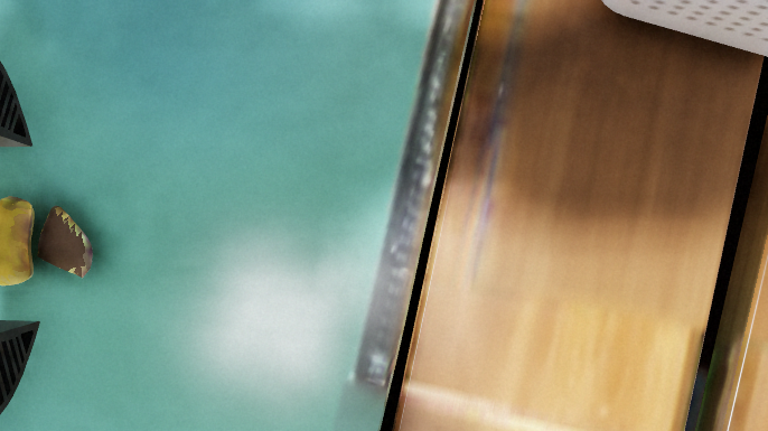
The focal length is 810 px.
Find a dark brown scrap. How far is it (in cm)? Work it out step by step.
Pixel: (63, 235)
Opposite edges: (42, 228), (92, 254)
Size in the image = sqrt((92 - 42)^2 + (254 - 228)^2) = 56 px
Real size: about 1.3 cm
Depth = focal length * real size / size in the image = 810 * 1.3 / 56 = 18.8 cm
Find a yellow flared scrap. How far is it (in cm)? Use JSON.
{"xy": [11, 218], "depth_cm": 18.8}
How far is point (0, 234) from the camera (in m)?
0.187
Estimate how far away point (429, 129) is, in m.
0.189
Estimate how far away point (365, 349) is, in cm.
19.0
